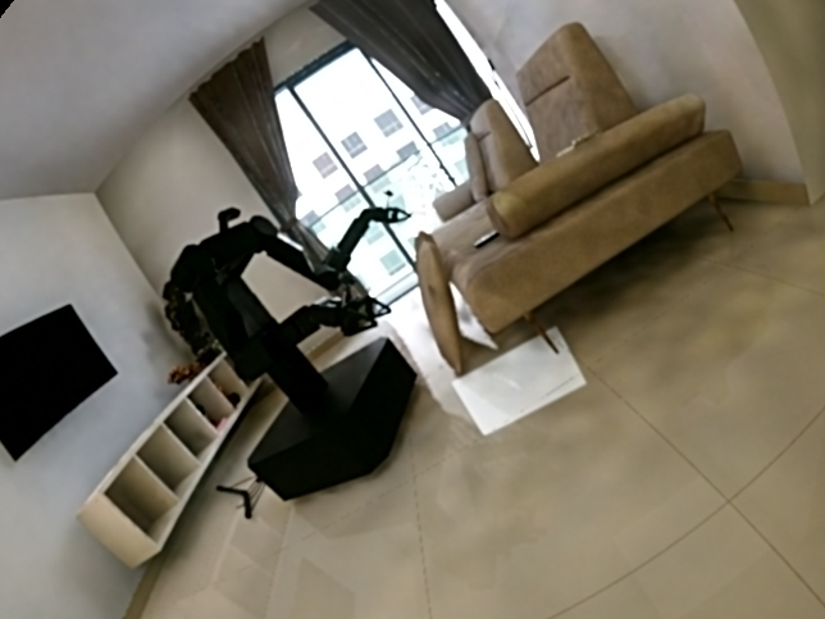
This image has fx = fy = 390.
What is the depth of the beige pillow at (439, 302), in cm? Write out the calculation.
Physical size ≈ 50.4 cm
Endpoints: (424, 240), (456, 371)
Apparent size = √((456 − 424)² + (371 − 240)²) = 135 px
Distance = focal length × physical size ÷ apparent size = 390 × 50.4 ÷ 135 = 145.6 cm
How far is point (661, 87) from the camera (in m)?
1.30
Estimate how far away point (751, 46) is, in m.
0.75
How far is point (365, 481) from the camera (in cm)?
125.5
